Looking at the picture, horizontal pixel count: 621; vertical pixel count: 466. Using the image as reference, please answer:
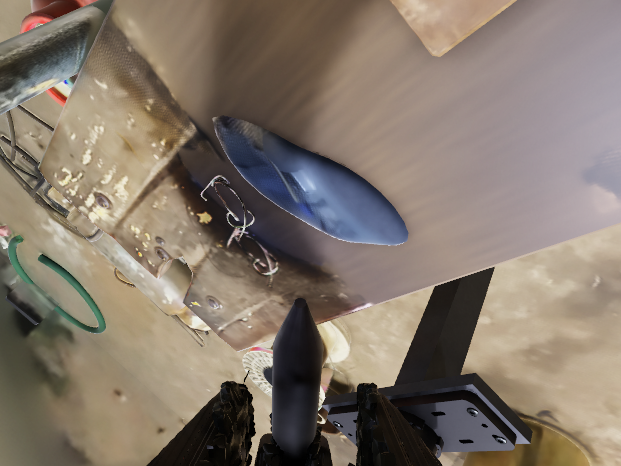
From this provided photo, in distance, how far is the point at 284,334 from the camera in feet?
0.29

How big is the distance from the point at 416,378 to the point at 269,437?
1.486 feet

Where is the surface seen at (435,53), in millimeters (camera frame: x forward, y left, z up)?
(269, -63, 91)

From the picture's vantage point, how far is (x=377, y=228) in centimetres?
38.0

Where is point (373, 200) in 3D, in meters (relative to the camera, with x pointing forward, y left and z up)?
(0.368, -0.043, 0.023)

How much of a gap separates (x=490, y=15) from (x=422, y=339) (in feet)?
1.36

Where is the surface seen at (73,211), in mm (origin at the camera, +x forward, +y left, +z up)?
(1225, 555, 50)

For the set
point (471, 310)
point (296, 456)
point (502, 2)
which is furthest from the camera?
point (471, 310)

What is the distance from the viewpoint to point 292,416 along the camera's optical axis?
10.4cm

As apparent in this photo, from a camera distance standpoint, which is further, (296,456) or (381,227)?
(381,227)

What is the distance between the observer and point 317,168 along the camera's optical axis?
1.211 ft

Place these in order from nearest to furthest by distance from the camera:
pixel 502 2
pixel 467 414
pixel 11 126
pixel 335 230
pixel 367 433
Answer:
pixel 367 433 → pixel 502 2 → pixel 335 230 → pixel 467 414 → pixel 11 126

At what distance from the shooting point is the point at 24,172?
1.76 meters

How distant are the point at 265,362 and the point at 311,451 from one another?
129.3 cm

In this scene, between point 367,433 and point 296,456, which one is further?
point 296,456

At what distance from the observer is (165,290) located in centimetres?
130.2

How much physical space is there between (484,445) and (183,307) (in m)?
0.96

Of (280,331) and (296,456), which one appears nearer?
(280,331)

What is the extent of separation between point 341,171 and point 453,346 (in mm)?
302

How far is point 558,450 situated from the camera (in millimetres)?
1292

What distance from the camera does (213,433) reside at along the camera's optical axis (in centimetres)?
7.3

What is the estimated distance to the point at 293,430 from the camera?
0.11 meters

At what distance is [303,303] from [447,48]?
0.22 metres
